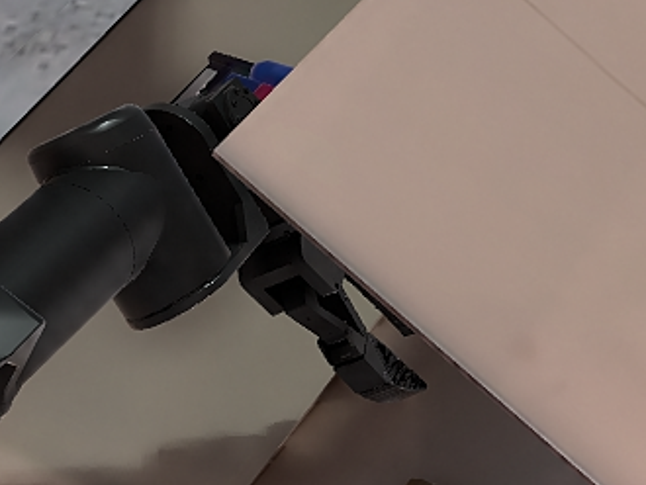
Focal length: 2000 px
Relative to the camera, pixel (502,18) sits at a depth of 1.07 m.
A string stretched from pixel (435,206) to pixel (425,458) would measure 0.46 m.
Relative to the camera, pixel (435,206) sits at a depth of 1.00 m.
From the lens, pixel (425,458) is about 1.42 m away.
The camera is separated from pixel (261,178) by 0.97 m.
